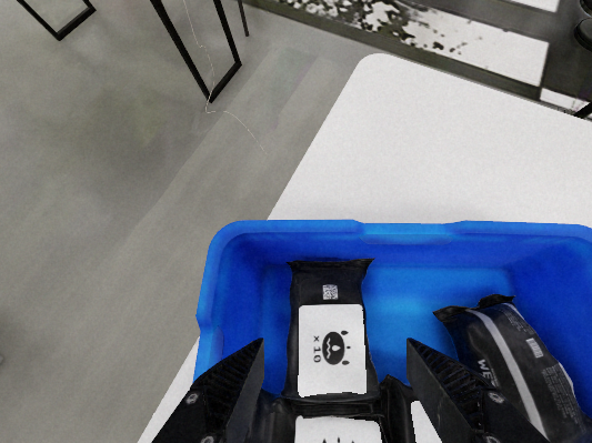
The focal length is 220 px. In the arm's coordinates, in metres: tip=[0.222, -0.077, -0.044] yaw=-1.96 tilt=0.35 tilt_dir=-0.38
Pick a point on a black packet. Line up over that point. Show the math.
Black packet: at (317, 294)
Going straight down, the gripper lands at: (331, 334)
Offset right in the image ≈ -0.012 m
Offset up in the image ≈ 0.031 m
Image right, in the arm's axes = (cos(yaw), sin(yaw)) = (cos(-1.96), sin(-1.96)) = (-0.379, -0.925)
Image up, in the arm's axes = (-sin(yaw), cos(yaw)) = (0.925, -0.379)
Move = offset right · image right + offset up · image up = -0.012 · (-0.379, -0.925) + 0.031 · (0.925, -0.379) = (0.033, -0.001) m
Goal = tip + move = (0.222, -0.077) + (0.033, -0.001) = (0.255, -0.078) m
Distance to move = √(0.033² + (-0.001)²) = 0.033 m
Lined up before moving (within 0.02 m)? 0.033 ≥ 0.02, so no
